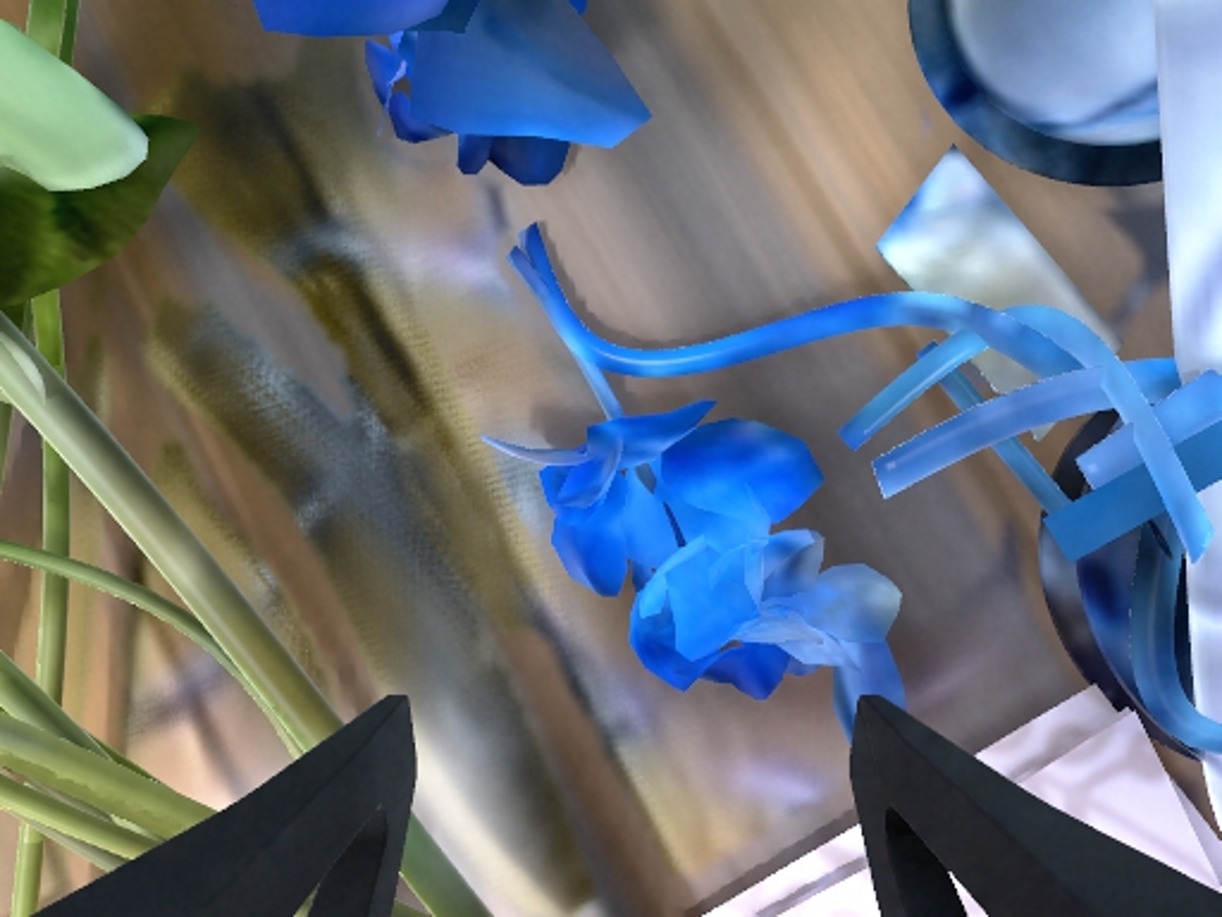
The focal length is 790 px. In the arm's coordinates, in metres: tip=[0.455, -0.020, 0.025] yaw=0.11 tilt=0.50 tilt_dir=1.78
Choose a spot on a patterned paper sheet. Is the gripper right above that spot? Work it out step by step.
Patterned paper sheet: pixel (1017, 751)
Spot straight below the gripper: (643, 666)
Offset right in the image: about 0.074 m
Offset up in the image: about -0.015 m
Image right, in the arm's axes = (cos(yaw), sin(yaw)) = (cos(0.11), sin(0.11)) = (0.994, 0.110)
Image up, in the arm's axes = (-sin(yaw), cos(yaw)) = (-0.110, 0.994)
Move = offset right * image right + offset up * image up = 0.074 * (0.994, 0.110) + (-0.015) * (-0.110, 0.994) = (0.075, -0.007) m
New position = tip + move = (0.455, -0.020) + (0.075, -0.007) = (0.530, -0.027) m
Length of the move = sqrt(0.075^2 + (-0.007)^2) = 0.075 m
Lined up (within 0.02 m)? 0.075 >= 0.02, so no
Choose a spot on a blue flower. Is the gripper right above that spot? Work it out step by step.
Blue flower: pixel (846, 622)
Spot straight below the gripper: (643, 666)
Offset right in the image: about 0.038 m
Offset up in the image: about 0.011 m
Image right, in the arm's axes = (cos(yaw), sin(yaw)) = (cos(0.11), sin(0.11)) = (0.994, 0.110)
Image up, in the arm's axes = (-sin(yaw), cos(yaw)) = (-0.110, 0.994)
Move = offset right * image right + offset up * image up = 0.038 * (0.994, 0.110) + 0.011 * (-0.110, 0.994) = (0.037, 0.015) m
New position = tip + move = (0.455, -0.020) + (0.037, 0.015) = (0.492, -0.005) m
Length of the move = sqrt(0.037^2 + 0.015^2) = 0.040 m
Lined up (within 0.02 m)? 0.040 >= 0.02, so no
